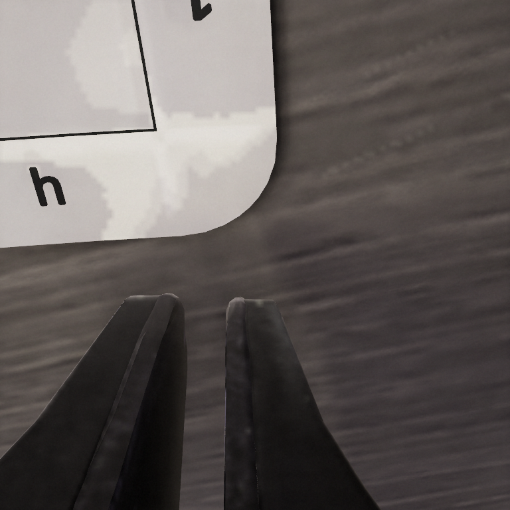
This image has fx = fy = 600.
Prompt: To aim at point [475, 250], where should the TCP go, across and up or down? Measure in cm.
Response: 4.5cm to the right; 0.6cm up

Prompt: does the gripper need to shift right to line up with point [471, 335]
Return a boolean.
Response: True

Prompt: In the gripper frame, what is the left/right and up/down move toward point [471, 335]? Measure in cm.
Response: 4.9cm to the right; 1.5cm down

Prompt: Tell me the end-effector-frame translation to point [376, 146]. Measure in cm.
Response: 2.5cm to the right; 2.6cm up; 2.9cm forward

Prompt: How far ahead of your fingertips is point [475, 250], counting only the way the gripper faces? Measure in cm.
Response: 3.3cm

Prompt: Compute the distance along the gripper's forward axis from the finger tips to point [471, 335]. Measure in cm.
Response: 3.8cm

